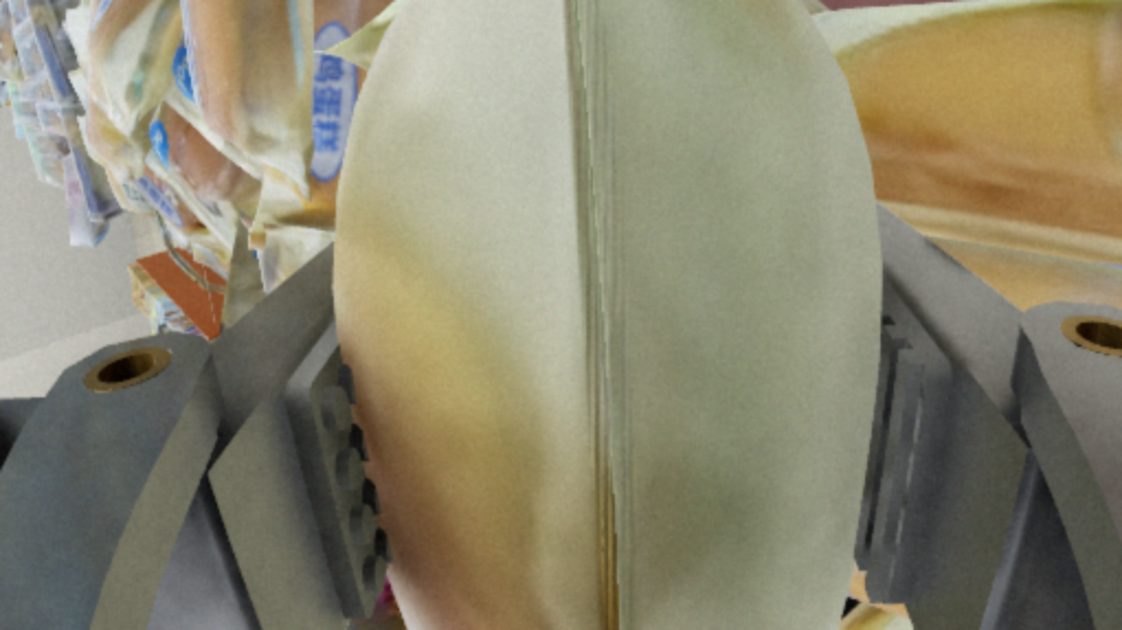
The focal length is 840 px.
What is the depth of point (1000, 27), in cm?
13.0
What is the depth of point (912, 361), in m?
0.054
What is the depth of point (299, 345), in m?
0.059
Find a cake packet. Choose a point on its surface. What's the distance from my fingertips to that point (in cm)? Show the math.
Where the fingertips would meet: pixel (620, 266), depth: about 10.6 cm
Cake packet: pixel (624, 455), depth: about 3.8 cm
Forward = object depth - fingertip depth = 3.8 - 10.6 = -6.8 cm
Right of the fingertips: about -0.1 cm
Down from the fingertips: about 1.7 cm
Total distance = sqrt(forward^2 + right^2 + down^2) = sqrt((-6.8)^2 + (-0.1)^2 + 1.7^2) = 7.0 cm
